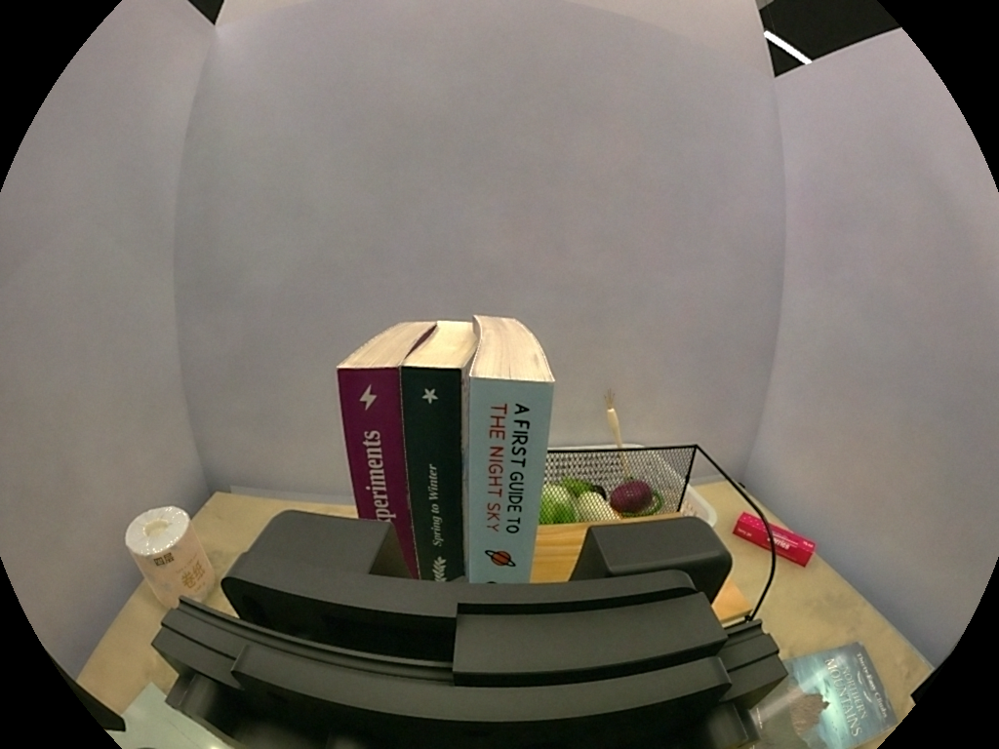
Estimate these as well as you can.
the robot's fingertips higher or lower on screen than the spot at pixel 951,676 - higher
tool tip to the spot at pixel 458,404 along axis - 1.9 centimetres
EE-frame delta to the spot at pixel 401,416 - 3.3 centimetres to the left, 7.1 centimetres up, 2.0 centimetres forward
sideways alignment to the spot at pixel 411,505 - 3.3 centimetres to the left
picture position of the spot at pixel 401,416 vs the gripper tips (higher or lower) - higher
